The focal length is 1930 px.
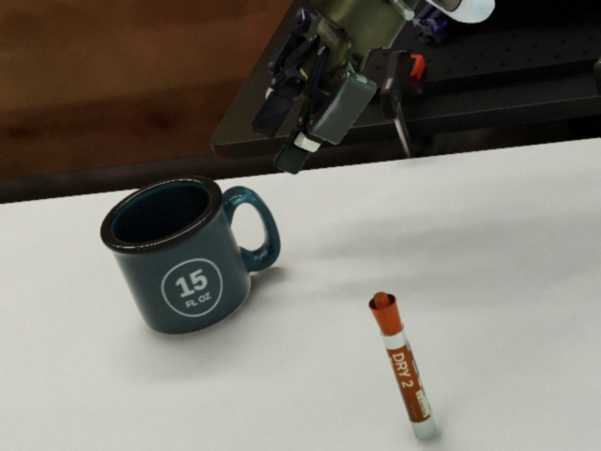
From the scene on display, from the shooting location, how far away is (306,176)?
1714 mm

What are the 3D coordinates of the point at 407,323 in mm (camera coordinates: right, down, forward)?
(81, 75, 1473)

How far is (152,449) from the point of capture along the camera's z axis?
144.0 cm

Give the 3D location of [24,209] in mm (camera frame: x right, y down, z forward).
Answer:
(-262, -16, 1832)

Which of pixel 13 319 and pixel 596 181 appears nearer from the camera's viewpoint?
pixel 596 181

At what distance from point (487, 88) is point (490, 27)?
92mm

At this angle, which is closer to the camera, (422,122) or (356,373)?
(356,373)

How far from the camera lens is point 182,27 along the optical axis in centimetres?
350.1

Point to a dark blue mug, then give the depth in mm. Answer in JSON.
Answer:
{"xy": [192, 292], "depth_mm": 1533}

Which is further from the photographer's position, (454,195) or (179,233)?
(454,195)

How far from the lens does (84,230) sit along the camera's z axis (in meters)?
1.759

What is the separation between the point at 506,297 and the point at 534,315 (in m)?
0.037

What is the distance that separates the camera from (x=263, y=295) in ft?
5.155

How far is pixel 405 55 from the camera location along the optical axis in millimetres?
1728

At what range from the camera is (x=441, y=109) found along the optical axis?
170.4 cm

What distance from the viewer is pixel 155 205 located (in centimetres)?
159.1

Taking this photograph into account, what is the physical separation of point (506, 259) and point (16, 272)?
1.559 feet

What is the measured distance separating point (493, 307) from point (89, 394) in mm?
330
